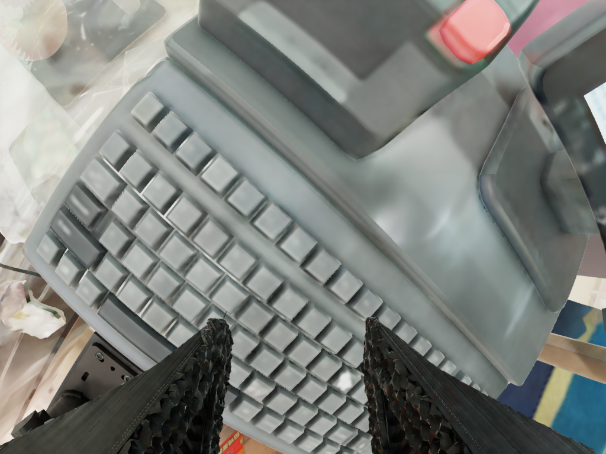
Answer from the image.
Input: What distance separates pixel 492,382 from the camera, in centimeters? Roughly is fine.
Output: 22 cm
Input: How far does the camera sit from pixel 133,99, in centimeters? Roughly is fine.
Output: 15 cm
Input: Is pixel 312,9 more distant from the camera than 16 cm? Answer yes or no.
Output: no
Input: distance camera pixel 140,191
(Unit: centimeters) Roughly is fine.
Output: 15 cm
